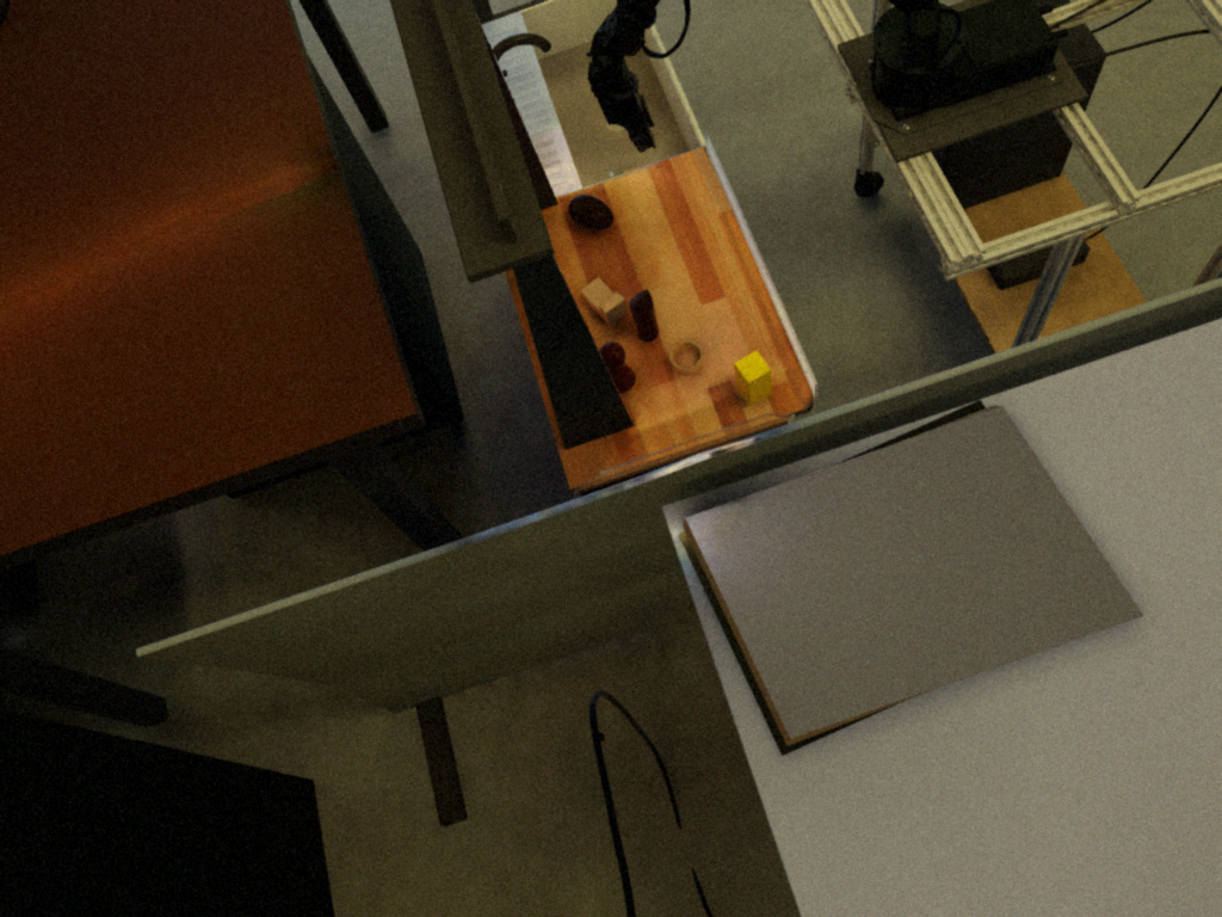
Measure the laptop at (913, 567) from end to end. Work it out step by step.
Physical span: about 31.0 cm
Edges: (729, 641), (1069, 505)
Span in the image = sqrt((1069 - 729)^2 + (641 - 505)^2) = 366 px
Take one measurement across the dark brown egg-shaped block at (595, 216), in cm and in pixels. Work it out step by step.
Physical span: about 5.8 cm
Edges: (570, 203), (611, 224)
Span in the image = sqrt((611 - 570)^2 + (224 - 203)^2) = 46 px
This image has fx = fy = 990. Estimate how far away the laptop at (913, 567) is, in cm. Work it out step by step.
Distance from the camera = focal length * physical span / span in the image = 990 * 31.0 / 366 = 83.9 cm
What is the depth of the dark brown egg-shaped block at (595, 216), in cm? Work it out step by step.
Distance from the camera = focal length * physical span / span in the image = 990 * 5.8 / 46 = 124.8 cm
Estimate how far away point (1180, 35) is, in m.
1.171
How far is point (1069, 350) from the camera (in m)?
0.940
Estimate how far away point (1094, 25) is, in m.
1.912
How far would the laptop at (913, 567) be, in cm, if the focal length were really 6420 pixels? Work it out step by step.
Distance from the camera = focal length * physical span / span in the image = 6420 * 31.0 / 366 = 543.8 cm
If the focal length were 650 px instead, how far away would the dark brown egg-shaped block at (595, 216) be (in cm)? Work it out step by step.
Distance from the camera = focal length * physical span / span in the image = 650 * 5.8 / 46 = 82.0 cm
